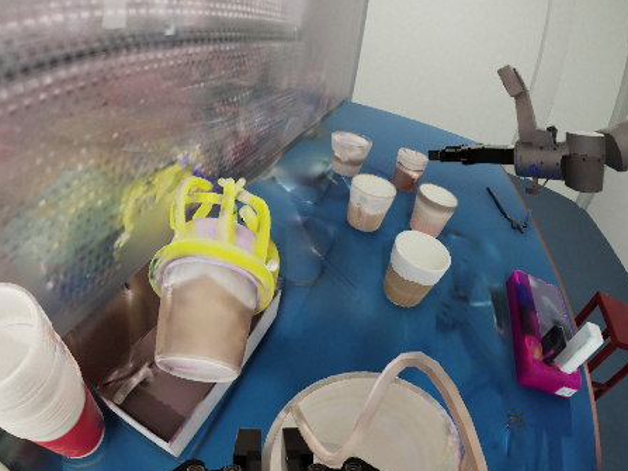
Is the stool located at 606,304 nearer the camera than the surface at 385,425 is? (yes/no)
No.

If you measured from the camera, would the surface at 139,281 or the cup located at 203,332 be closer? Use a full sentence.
Of the surface at 139,281 and the cup located at 203,332, nearest the camera position is the cup located at 203,332.

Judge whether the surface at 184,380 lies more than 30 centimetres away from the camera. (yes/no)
No.

